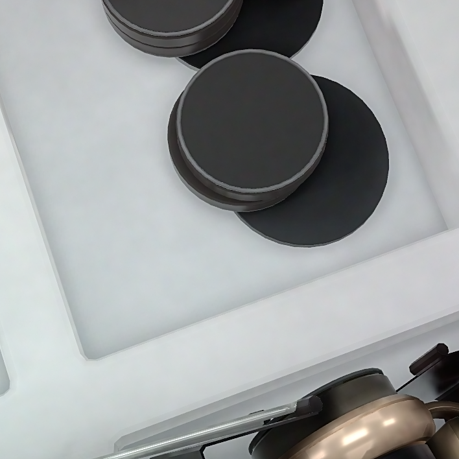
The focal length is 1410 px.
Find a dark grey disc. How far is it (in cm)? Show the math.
Position in the image: (255, 117)
Opposite edges: (175, 125), (328, 125)
Apparent size = 328 − 175 = 153 px
Actual size ≈ 3.4 cm
Depth = focal length × actual size ÷ apparent size = 1410 × 3.4 ÷ 153 = 31.3 cm
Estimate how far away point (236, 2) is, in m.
0.328
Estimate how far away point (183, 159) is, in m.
0.322
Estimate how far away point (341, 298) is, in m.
0.301
